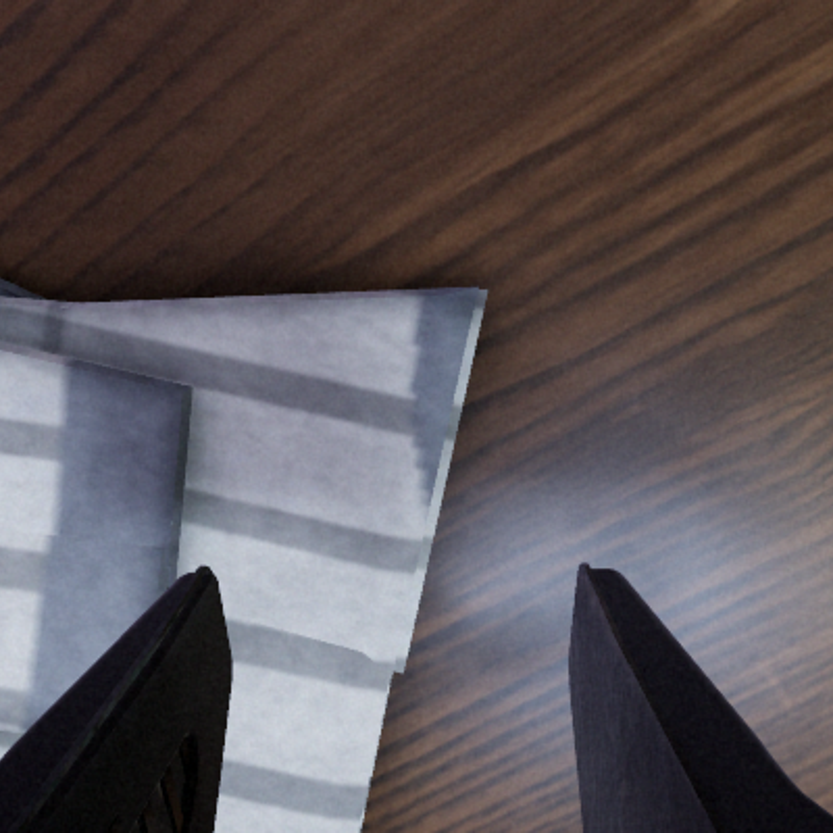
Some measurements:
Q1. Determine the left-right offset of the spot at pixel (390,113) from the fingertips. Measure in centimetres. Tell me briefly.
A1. About 0.4 cm to the left.

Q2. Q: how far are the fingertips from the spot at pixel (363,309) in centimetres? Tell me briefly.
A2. Roughly 8.6 cm.

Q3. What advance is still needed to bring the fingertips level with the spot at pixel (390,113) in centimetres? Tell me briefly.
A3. It's 10.8 cm.

